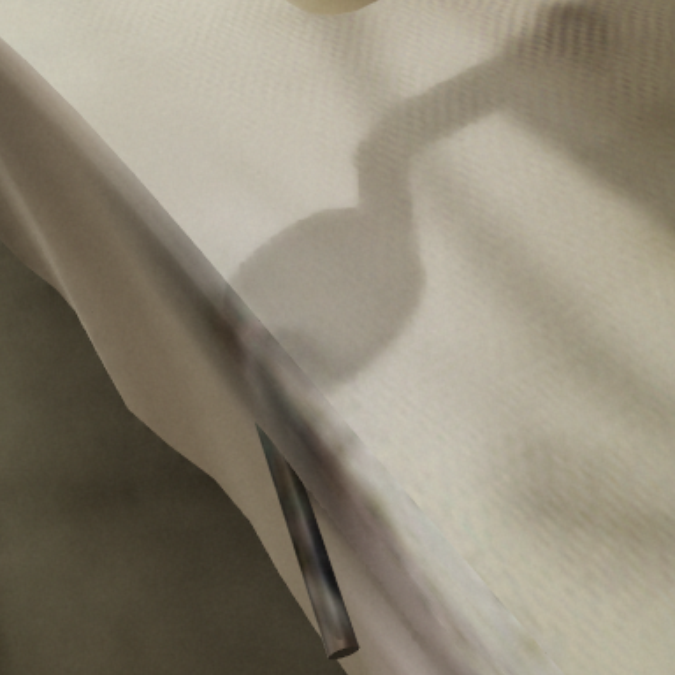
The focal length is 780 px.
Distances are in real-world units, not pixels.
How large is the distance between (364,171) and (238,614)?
0.349 meters

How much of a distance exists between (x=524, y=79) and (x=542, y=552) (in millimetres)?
79

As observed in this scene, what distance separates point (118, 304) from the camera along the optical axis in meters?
0.175

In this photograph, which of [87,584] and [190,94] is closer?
[190,94]

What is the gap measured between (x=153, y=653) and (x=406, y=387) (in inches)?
14.26

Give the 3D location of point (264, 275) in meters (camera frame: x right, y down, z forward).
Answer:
(-0.010, -0.008, 0.100)

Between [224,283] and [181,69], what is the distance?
1.87 inches

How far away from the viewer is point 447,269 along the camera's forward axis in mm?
102

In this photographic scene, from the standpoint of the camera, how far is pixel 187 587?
420 mm

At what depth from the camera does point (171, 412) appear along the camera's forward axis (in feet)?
0.696

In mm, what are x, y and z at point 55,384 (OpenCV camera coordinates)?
(-184, 30, 496)

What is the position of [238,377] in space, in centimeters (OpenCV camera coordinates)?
(-1.3, 0.5, 10.3)

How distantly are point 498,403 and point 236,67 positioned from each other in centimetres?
7.3

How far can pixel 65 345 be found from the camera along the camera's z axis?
20.23 inches

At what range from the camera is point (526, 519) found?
0.081 meters

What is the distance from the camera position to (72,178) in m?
0.130

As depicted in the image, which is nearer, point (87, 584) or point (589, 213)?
point (589, 213)

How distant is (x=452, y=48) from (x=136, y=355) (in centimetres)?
11.0

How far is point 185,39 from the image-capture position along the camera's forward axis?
0.132 m

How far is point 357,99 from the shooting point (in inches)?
4.83
